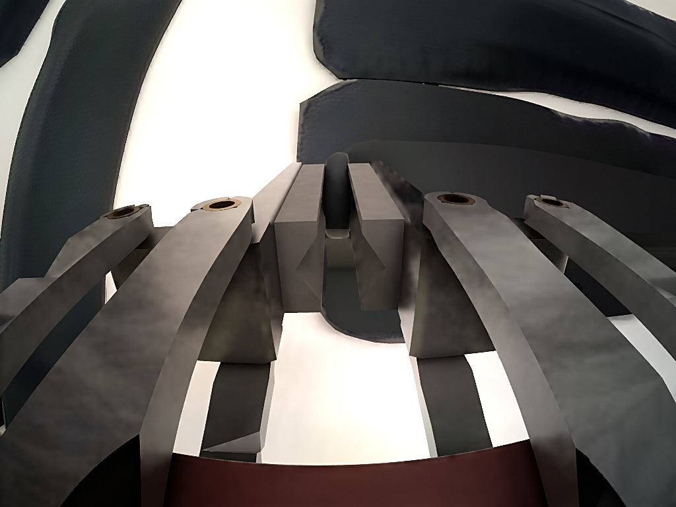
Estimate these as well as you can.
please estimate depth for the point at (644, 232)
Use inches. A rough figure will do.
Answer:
5 inches
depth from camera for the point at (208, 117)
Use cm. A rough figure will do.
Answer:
20 centimetres
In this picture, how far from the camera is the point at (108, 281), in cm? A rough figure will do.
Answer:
20 centimetres
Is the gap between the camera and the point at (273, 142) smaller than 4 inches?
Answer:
No
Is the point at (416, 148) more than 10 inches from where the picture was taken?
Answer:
No
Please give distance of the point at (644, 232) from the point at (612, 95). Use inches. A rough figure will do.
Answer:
6 inches
